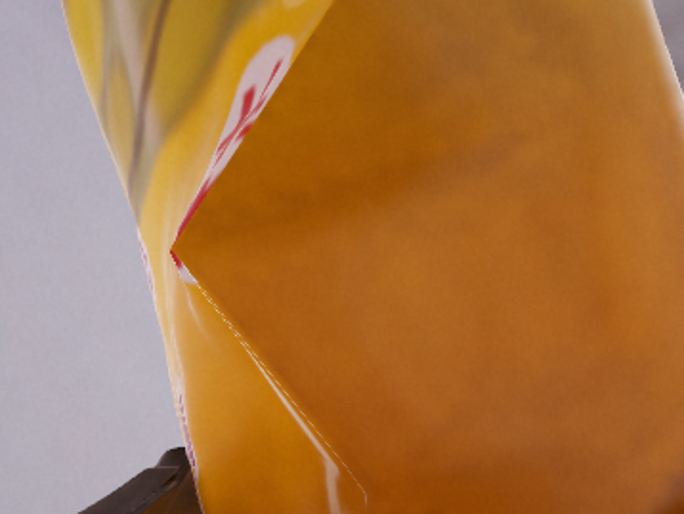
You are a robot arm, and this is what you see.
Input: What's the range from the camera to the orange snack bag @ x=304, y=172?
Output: 0.102 m.
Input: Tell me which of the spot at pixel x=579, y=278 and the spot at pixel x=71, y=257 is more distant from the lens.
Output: The spot at pixel x=71, y=257.
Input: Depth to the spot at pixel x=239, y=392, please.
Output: 0.098 m.
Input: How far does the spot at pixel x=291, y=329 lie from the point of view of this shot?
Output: 0.097 m.
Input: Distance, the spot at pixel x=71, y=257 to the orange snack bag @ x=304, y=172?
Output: 0.428 m.
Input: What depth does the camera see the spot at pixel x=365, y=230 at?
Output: 0.103 m.
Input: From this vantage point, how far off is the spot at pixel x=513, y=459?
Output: 0.094 m.
